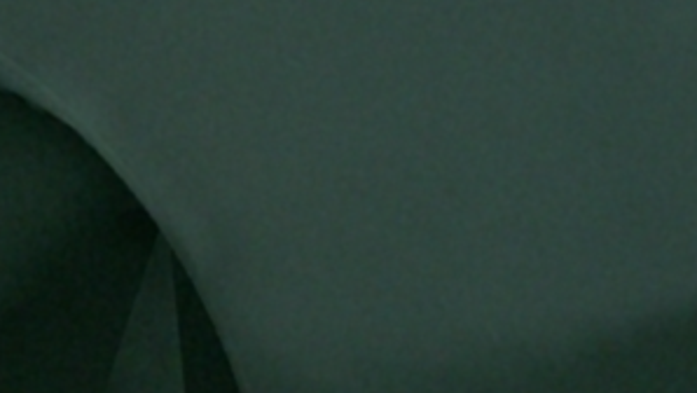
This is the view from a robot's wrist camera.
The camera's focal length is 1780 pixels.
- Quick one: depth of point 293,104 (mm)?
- 69 mm from the camera.
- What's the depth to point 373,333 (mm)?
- Roughly 67 mm.
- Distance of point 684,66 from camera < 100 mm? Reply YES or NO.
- YES
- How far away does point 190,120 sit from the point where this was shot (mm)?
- Depth: 69 mm.
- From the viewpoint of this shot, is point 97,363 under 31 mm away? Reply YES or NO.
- NO
